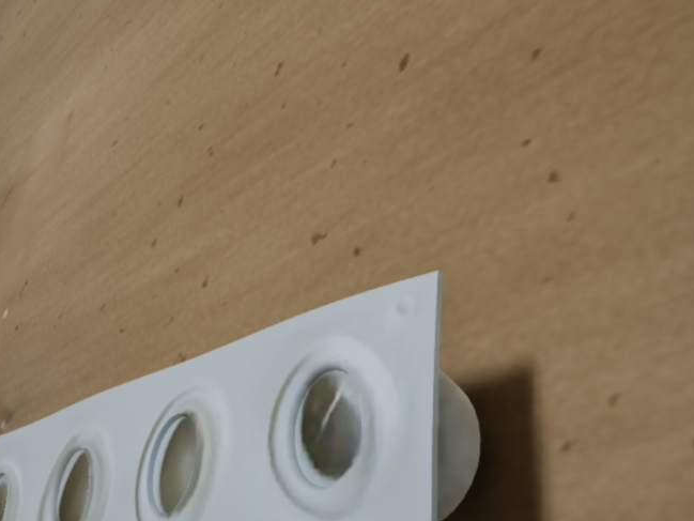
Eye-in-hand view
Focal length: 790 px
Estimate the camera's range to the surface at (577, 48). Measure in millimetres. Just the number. 214
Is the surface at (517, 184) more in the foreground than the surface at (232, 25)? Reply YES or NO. YES
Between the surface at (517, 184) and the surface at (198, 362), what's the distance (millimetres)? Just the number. 99
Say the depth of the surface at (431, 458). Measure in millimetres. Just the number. 145
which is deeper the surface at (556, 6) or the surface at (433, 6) surface at (433, 6)
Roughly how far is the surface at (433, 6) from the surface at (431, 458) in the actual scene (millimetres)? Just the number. 172
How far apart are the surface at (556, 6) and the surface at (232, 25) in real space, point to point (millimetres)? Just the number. 191
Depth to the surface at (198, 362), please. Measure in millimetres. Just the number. 214
